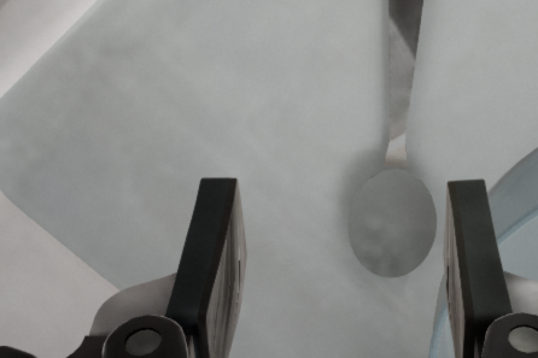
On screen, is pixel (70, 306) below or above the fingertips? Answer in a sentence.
In the picture, pixel (70, 306) is below the fingertips.
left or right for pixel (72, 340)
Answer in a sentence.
With the gripper as reference, pixel (72, 340) sits to the left.
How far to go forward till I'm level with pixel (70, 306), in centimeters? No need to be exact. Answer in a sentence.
The axial distance from the jaws to pixel (70, 306) is 5 cm.
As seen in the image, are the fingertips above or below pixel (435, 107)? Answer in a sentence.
The fingertips appear below pixel (435, 107) in the image.
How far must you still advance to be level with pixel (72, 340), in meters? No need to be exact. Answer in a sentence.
The forward offset of pixel (72, 340) from the gripper's fingertips along the approach axis is 0.04 m.
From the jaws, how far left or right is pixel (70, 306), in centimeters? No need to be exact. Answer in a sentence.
The side-to-side move that centers the gripper on pixel (70, 306) is 8 cm left.
